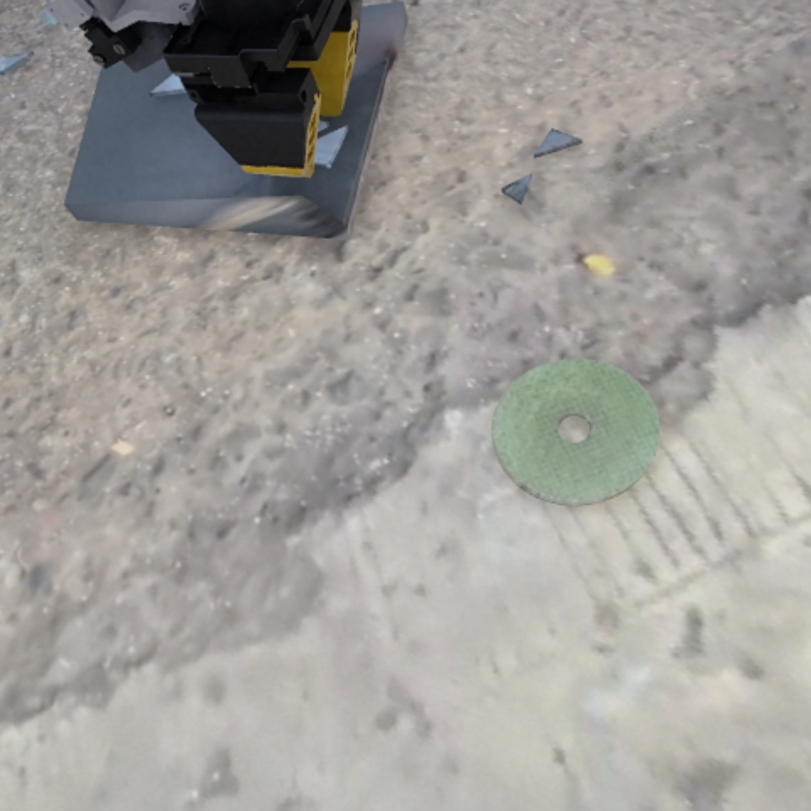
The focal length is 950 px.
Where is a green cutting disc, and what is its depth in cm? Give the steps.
Pixel: (619, 399)
Edges: (491, 432), (658, 432)
Size in pixels = 658 - 491 = 167 px
True size ≈ 8.0 cm
Depth = focal length * true size / size in pixels = 950 * 8.0 / 167 = 45.5 cm
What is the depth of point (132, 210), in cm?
54.2
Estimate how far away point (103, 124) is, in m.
0.578
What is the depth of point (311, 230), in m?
0.530
